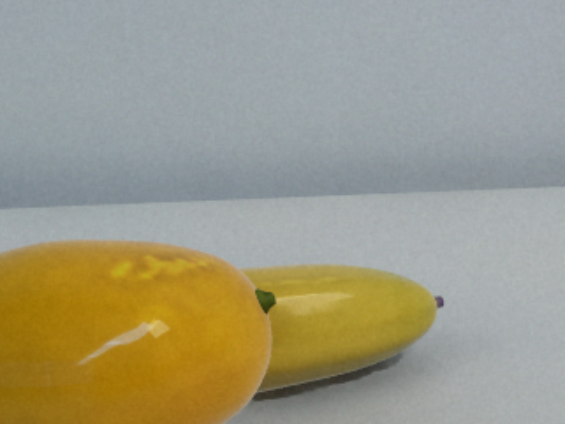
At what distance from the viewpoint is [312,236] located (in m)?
0.61

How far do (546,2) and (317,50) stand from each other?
0.10 m

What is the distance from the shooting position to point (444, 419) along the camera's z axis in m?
0.42

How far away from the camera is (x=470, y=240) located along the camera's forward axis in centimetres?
59.7

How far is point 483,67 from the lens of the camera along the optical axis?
26.11 inches

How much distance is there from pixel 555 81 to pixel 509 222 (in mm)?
77

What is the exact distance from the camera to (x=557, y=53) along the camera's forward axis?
0.66 m

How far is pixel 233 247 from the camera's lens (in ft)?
1.99

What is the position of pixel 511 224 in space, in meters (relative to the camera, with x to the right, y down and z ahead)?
(0.088, 0.005, 0.616)

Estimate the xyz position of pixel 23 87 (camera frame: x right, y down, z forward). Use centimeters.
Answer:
(-10.7, -5.2, 67.7)

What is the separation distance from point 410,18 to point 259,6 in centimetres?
6.2

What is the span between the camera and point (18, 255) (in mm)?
374

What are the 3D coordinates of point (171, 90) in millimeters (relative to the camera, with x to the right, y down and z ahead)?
(-46, -50, 674)

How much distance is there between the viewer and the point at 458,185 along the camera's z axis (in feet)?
2.22

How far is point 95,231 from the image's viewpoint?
25.28 inches

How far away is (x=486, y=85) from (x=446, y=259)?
0.387ft
